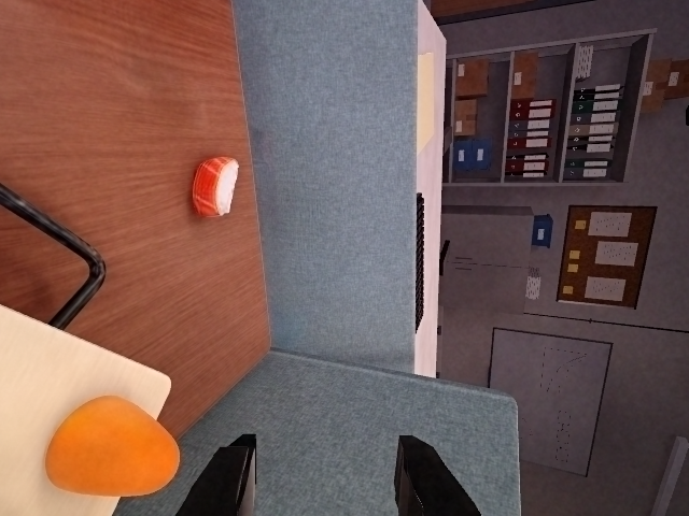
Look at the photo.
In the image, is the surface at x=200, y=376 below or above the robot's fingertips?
above
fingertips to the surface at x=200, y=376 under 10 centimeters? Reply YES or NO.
NO
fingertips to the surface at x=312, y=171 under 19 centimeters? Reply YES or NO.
NO
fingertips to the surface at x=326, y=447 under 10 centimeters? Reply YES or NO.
NO
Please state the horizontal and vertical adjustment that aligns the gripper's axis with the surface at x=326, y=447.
left by 1.0 centimeters; down by 13.2 centimeters
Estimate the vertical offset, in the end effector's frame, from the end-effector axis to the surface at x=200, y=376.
down by 7.9 centimeters
